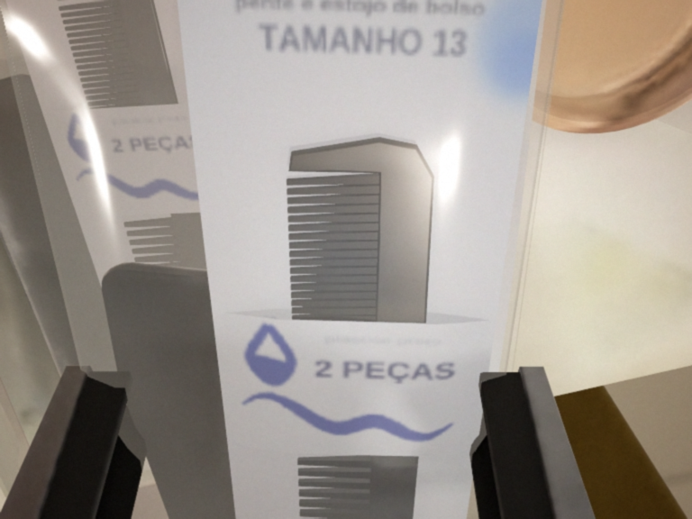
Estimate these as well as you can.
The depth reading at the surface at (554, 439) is 0.108 m.
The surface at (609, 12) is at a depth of 0.174 m.
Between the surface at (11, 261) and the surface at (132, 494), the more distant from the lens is the surface at (11, 261).
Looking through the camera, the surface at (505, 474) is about 0.105 m away.
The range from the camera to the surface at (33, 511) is 0.099 m.
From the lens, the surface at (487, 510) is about 0.116 m away.
